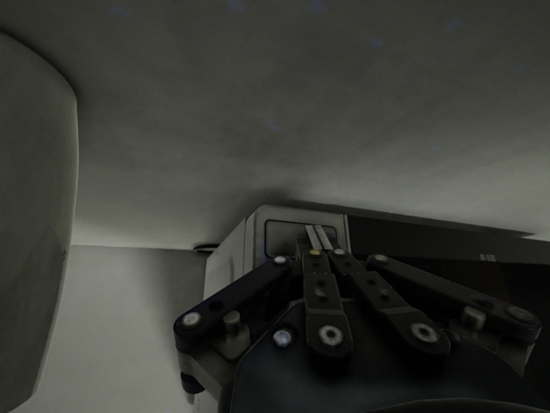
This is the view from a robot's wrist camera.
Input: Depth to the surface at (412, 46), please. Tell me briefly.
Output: The depth is 81 millimeters.
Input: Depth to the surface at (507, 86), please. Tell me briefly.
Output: The depth is 97 millimeters.
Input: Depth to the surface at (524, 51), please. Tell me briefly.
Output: The depth is 83 millimeters.
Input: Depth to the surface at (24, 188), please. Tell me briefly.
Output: The depth is 67 millimeters.
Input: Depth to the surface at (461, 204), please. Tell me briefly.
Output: The depth is 228 millimeters.
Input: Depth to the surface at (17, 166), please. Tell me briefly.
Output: The depth is 66 millimeters.
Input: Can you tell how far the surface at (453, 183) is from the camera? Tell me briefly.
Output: The depth is 185 millimeters.
